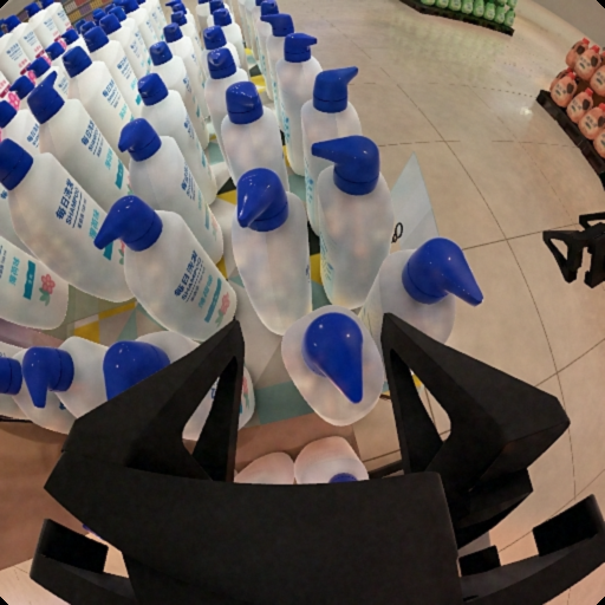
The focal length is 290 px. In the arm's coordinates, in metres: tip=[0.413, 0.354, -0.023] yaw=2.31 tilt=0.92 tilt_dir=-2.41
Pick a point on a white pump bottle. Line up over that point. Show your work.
White pump bottle: at (260, 192)
Going straight down, the gripper lands at: (312, 341)
Gap right in the picture ≈ -0.028 m
Gap up in the picture ≈ 0.094 m
Picture right, in the arm's axes = (cos(yaw), sin(yaw)) = (cos(2.31), sin(2.31)) = (-0.674, 0.739)
Picture up, in the arm's axes = (-sin(yaw), cos(yaw)) = (-0.739, -0.674)
Move = gap right * picture right + gap up * picture up = -0.028 * (-0.674, 0.739) + 0.094 * (-0.739, -0.674) = (-0.051, -0.084) m
Target = tip + move = (0.413, 0.354) + (-0.051, -0.084) = (0.362, 0.270) m
Distance to move = sqrt((-0.051)^2 + (-0.084)^2) = 0.098 m
Lined up already (within 0.02 m)? 0.098 >= 0.02, so no
